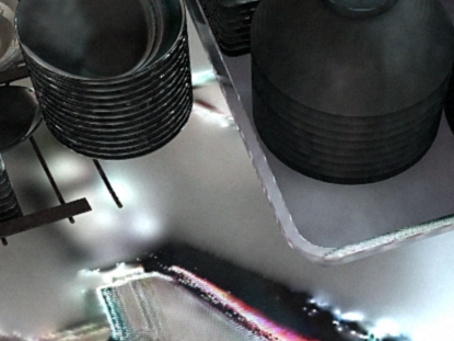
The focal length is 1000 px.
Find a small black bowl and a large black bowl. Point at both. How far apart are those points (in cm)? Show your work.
Small black bowl: at (106, 14), depth ≈ 85.4 cm
Large black bowl: at (391, 38), depth ≈ 81.7 cm
Difference in the image plane ≈ 24.2 cm
Depth difference = 85.4 - 81.7 = 3.7 cm
Distance = sqrt(difference in the image plane^2 + depth difference^2) = sqrt(24.2^2 + 3.7^2) = 24.5 cm
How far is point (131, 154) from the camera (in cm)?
90.1
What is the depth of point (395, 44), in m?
0.819
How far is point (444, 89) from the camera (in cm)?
88.2
